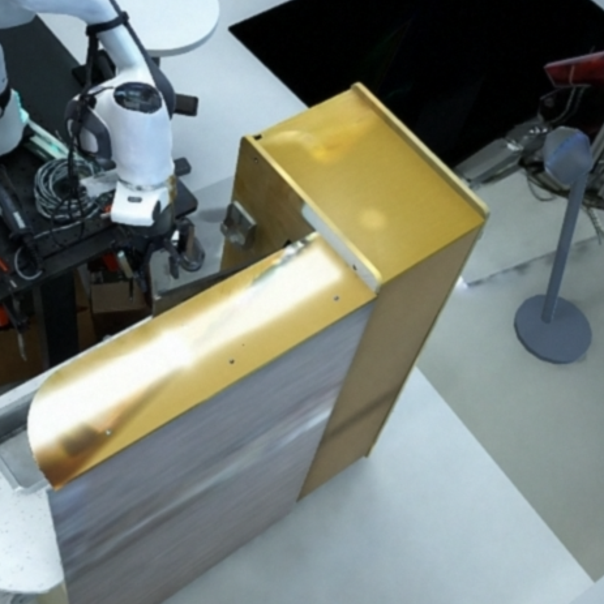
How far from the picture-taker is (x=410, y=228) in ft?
5.73

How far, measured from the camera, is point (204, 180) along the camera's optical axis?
10.023 ft

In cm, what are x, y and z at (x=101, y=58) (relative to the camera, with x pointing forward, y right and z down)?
(220.8, -44.6, -54.2)

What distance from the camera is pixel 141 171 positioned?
1.46 metres

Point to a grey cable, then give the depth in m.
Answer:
(63, 174), 2.005 m

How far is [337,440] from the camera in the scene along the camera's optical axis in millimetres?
2278

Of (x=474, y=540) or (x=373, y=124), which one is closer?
(x=373, y=124)

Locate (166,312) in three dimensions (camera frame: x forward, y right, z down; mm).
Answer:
(1590, -219, 17)

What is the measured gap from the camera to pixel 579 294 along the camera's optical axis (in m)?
3.04

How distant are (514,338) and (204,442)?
4.869ft

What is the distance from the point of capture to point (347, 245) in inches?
66.13

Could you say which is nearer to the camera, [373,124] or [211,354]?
[211,354]

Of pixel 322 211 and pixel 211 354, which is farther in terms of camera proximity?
pixel 322 211

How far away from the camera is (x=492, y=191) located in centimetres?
323.2

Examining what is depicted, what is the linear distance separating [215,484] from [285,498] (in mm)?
478

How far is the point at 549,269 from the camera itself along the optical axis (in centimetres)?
308.2

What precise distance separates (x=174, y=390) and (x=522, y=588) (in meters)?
1.36

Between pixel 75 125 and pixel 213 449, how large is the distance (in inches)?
24.06
